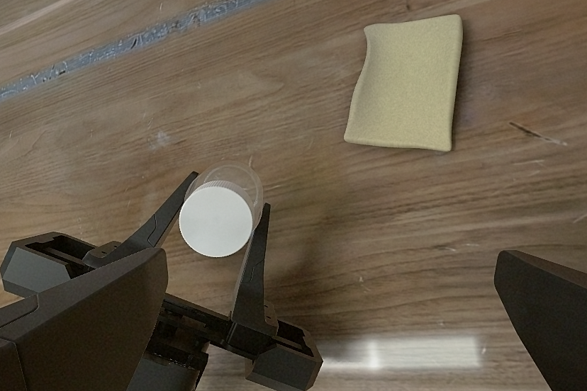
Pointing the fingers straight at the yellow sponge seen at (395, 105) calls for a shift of seven centimetres to the right and two centimetres up.
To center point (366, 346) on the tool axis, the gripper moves four centimetres to the right and fifteen centimetres down.
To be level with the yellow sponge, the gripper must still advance twenty-three centimetres.
